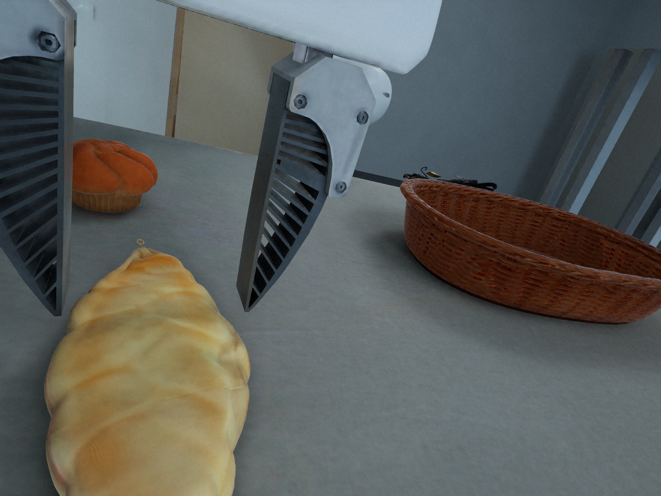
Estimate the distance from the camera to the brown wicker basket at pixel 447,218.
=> 35.9 cm
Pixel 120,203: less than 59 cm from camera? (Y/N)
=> Y
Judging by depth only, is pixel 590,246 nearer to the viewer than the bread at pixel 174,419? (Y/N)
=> N
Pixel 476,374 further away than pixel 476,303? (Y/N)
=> N
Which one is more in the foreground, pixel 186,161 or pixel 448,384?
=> pixel 448,384
